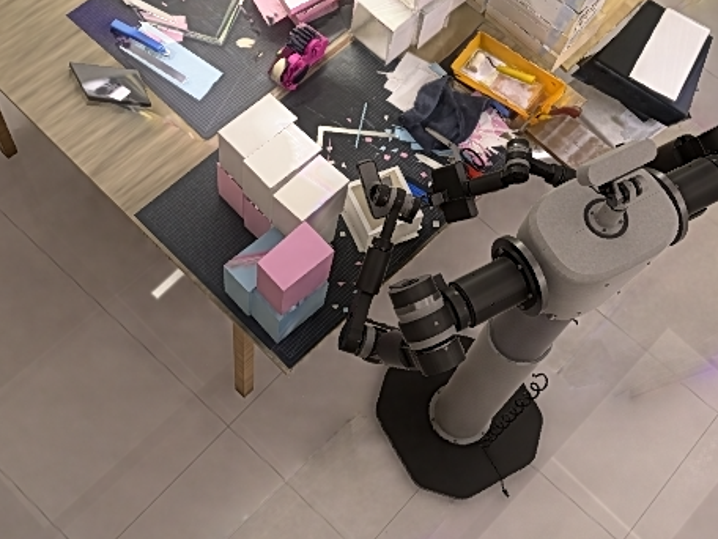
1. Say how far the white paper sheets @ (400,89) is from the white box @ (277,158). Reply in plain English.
From the white paper sheets @ (400,89) to the white box @ (277,158) it is 0.64 m.
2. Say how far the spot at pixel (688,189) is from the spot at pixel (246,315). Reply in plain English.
From the spot at pixel (688,189) to the spot at pixel (246,315) it is 1.12 m.
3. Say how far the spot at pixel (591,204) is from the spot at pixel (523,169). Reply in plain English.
From the spot at pixel (591,204) to the spot at pixel (523,169) it is 0.42 m.
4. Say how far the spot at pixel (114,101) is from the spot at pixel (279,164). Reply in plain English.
From the spot at pixel (114,101) to the spot at pixel (279,164) it is 0.67 m.
